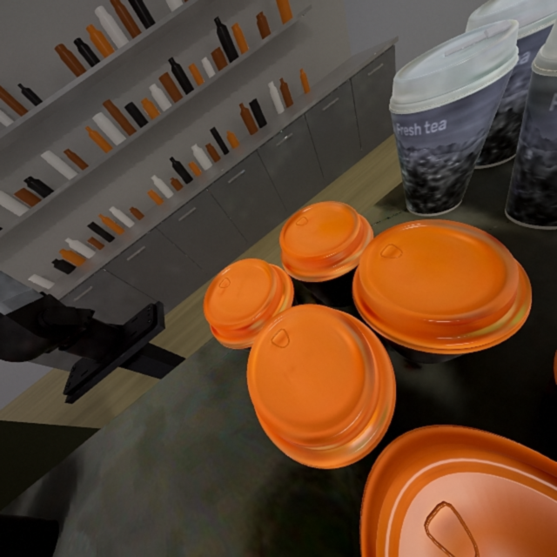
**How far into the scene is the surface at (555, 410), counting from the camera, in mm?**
Depth: 93mm.

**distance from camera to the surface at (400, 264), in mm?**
Approximately 124mm.

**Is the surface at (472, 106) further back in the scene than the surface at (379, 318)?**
Yep.

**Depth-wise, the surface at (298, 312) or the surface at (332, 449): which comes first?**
The surface at (332, 449) is in front.

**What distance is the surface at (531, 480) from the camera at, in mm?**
The camera is 60mm from the surface at (531, 480).

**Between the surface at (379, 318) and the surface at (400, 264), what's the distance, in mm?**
About 36mm.

